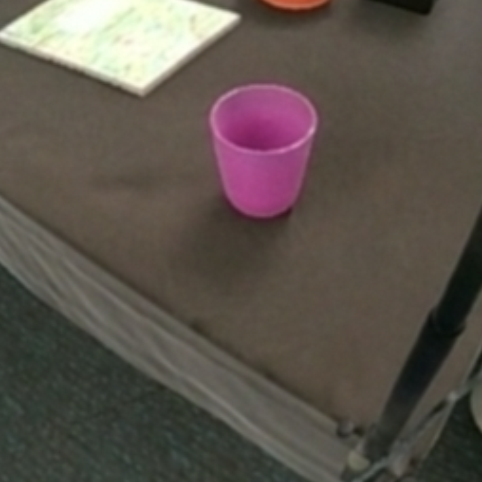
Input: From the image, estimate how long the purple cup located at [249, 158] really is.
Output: around 0.10 m
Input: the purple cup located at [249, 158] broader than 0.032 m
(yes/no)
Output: yes
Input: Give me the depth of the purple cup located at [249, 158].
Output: around 0.39 m
